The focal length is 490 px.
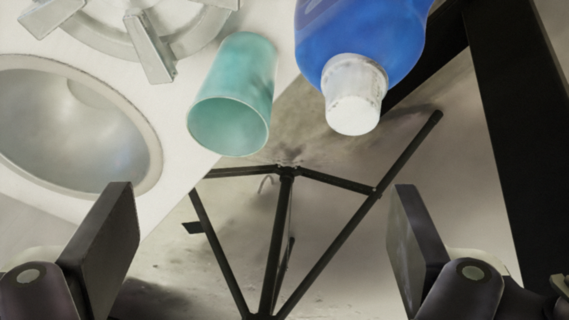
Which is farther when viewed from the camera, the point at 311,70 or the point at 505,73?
the point at 505,73

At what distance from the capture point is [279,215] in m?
0.938

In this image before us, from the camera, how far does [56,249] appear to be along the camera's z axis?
11.3cm

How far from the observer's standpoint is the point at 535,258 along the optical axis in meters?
0.380

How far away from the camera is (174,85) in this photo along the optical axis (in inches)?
13.47

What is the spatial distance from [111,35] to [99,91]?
0.058 m

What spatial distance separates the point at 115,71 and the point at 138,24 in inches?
2.86

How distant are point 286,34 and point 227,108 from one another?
59 millimetres

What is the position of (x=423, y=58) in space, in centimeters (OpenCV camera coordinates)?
(20.4, -14.9, 71.8)

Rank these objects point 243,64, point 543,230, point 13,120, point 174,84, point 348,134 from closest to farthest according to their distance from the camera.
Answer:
point 348,134
point 243,64
point 174,84
point 543,230
point 13,120

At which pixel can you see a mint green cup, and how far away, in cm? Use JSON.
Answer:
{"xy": [216, 115], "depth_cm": 30.1}

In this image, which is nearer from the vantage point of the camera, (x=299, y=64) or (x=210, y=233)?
(x=299, y=64)

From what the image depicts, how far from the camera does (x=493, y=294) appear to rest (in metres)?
0.091

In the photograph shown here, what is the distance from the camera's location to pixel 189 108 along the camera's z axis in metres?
0.263

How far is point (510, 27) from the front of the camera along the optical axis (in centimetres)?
53.8

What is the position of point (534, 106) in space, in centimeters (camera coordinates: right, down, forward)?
(23.2, -5.0, 45.4)

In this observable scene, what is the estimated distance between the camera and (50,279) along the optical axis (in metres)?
0.096

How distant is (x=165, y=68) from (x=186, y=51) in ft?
0.057
